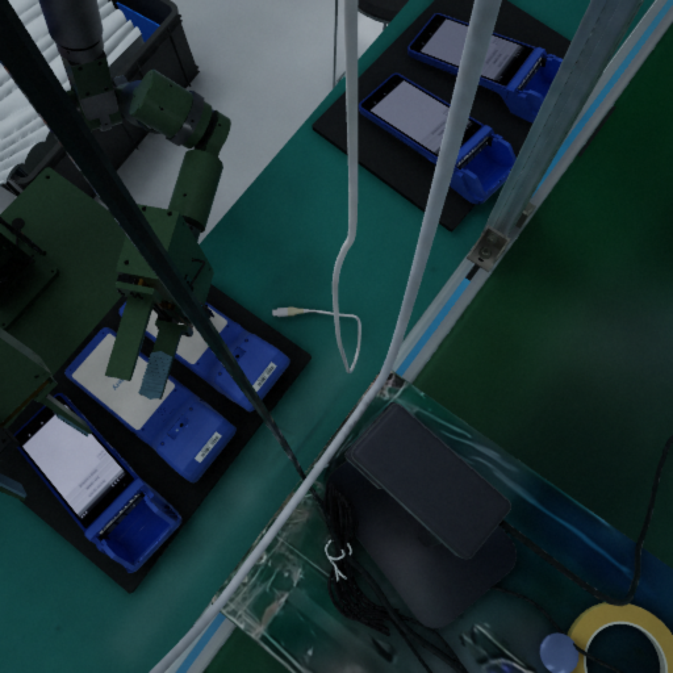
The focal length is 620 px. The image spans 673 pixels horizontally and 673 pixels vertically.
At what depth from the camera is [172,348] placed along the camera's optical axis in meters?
0.68

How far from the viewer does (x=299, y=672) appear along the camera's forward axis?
1.972 feet

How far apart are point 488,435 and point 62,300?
0.98 metres

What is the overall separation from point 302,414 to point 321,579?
213mm

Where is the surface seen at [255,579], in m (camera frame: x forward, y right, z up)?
(0.625, -0.081, -0.243)

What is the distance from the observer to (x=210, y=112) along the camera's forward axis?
2.204ft

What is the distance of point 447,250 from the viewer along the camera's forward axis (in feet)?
2.73

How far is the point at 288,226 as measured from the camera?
84.8cm

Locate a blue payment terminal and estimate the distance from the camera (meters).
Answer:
(97,473), 0.717 meters

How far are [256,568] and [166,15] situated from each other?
1.50m

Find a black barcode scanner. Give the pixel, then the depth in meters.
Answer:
(418, 475), 0.436 meters

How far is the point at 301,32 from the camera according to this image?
181.6 cm

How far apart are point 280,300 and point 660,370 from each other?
1.617 ft

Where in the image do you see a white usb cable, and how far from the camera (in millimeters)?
(352, 166), 214 millimeters

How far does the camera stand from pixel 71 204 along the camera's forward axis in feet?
4.58

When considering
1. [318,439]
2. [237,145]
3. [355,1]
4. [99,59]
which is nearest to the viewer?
[355,1]

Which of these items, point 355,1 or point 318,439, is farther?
point 318,439

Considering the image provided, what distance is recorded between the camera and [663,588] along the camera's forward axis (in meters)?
0.61

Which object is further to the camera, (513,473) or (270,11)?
(270,11)

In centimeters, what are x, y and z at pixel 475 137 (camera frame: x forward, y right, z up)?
(81.2, 18.1, 26.0)
